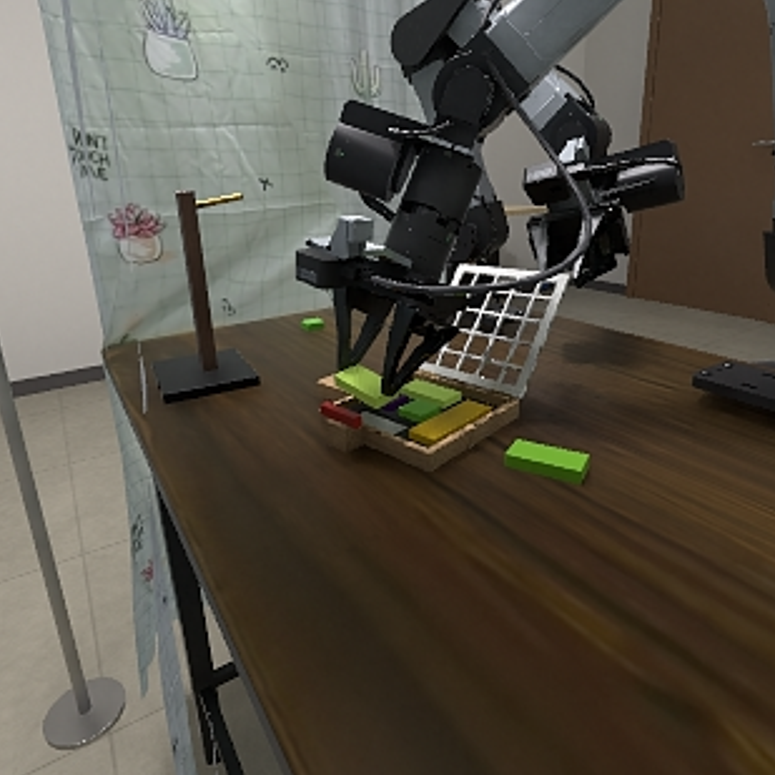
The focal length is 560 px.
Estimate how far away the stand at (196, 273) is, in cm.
57.6
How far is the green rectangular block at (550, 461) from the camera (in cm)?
39.9
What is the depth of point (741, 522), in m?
0.347
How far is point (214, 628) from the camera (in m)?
1.239
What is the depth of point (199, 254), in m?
0.588
